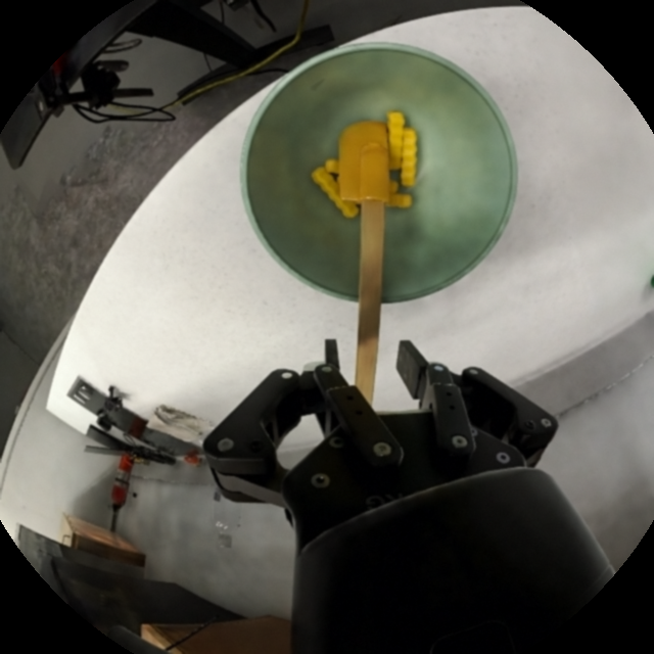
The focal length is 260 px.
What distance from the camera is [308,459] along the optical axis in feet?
0.238

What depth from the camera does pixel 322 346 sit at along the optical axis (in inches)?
13.88

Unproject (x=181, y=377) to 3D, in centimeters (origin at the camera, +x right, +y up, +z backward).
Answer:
(-26.4, -9.2, -41.8)

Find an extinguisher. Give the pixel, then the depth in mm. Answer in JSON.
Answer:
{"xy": [124, 469], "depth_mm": 934}

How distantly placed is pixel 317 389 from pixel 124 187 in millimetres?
1447

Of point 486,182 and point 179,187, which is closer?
point 486,182

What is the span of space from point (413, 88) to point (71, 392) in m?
1.031

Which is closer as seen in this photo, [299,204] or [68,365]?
[299,204]

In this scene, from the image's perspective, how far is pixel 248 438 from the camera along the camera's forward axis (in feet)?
0.249

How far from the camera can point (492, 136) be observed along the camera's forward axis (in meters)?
0.105

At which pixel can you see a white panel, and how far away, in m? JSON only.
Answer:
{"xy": [48, 362], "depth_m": 0.920}

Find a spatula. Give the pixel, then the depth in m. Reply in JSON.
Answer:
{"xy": [359, 145], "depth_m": 0.156}

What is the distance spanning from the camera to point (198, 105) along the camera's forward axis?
0.689 metres

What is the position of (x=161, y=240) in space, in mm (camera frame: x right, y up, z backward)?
(-177, 93, -232)

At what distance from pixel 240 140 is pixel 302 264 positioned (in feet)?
0.408

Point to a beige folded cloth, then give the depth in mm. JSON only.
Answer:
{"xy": [158, 421], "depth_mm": 537}

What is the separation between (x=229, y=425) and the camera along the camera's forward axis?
0.266ft

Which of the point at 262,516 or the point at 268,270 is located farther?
the point at 262,516

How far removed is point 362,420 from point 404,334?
27.1 cm

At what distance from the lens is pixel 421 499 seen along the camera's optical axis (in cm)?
3.6

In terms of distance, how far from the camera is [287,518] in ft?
0.215
